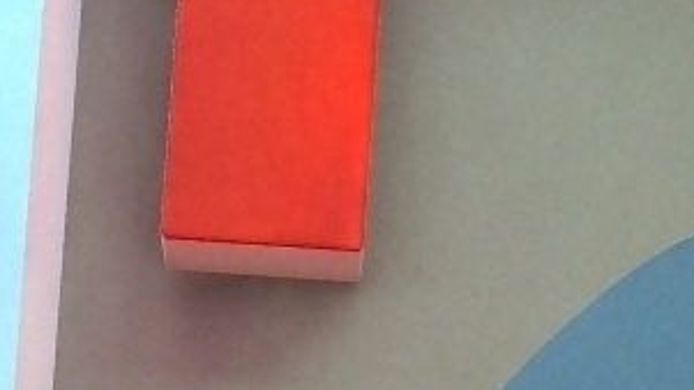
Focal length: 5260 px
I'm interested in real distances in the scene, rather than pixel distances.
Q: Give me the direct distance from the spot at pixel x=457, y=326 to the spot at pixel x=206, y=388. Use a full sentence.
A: The straight-line distance between the spot at pixel x=457, y=326 and the spot at pixel x=206, y=388 is 3.9 cm.
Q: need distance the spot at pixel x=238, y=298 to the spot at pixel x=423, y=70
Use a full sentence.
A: As the crow flies, the spot at pixel x=238, y=298 to the spot at pixel x=423, y=70 is 4.5 cm.
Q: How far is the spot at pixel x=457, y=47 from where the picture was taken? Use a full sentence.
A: The z-distance from the camera to the spot at pixel x=457, y=47 is 79.5 cm.
